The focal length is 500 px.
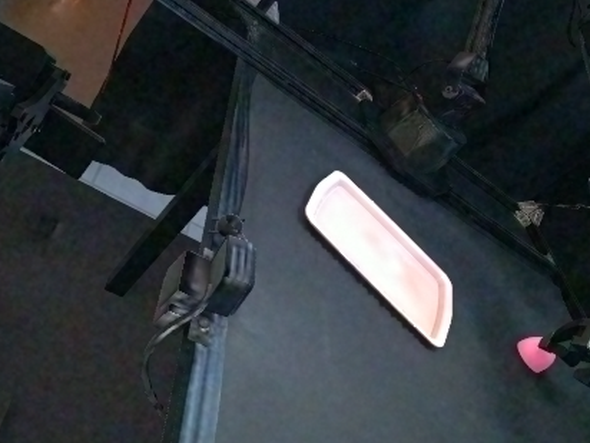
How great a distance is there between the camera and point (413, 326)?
55.8cm

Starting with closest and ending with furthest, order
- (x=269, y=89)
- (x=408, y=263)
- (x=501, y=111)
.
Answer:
(x=408, y=263) < (x=269, y=89) < (x=501, y=111)

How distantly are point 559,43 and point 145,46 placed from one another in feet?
2.55

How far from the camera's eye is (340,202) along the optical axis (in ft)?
2.09

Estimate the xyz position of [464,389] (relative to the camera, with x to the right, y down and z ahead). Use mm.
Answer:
(185, 183, 568)

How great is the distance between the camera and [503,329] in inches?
28.70

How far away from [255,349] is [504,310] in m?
0.51

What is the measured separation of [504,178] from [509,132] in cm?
12.7

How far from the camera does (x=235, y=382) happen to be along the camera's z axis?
0.37 metres

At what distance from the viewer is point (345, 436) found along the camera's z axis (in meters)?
0.41

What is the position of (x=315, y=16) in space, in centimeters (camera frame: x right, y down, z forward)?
(3.8, -37.6, 90.8)

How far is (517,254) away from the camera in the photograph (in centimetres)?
98.1

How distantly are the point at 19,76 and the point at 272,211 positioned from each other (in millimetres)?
349

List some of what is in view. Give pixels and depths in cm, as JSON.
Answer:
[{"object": "pale pink rectangular tray", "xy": [395, 254], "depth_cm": 64.9}]

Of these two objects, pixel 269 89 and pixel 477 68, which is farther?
pixel 477 68

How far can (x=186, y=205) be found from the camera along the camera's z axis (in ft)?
3.46

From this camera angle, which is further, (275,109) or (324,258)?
(275,109)

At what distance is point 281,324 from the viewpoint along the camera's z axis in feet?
1.44
